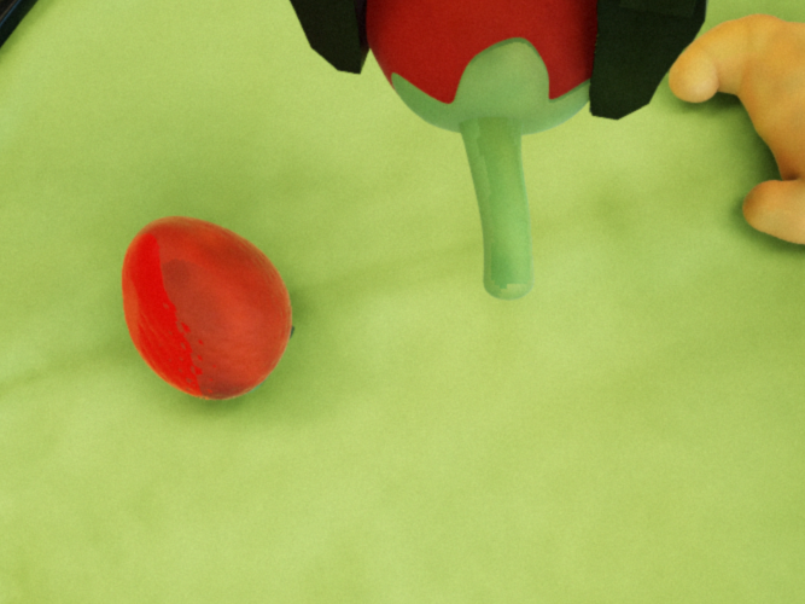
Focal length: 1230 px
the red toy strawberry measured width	0.041 meters
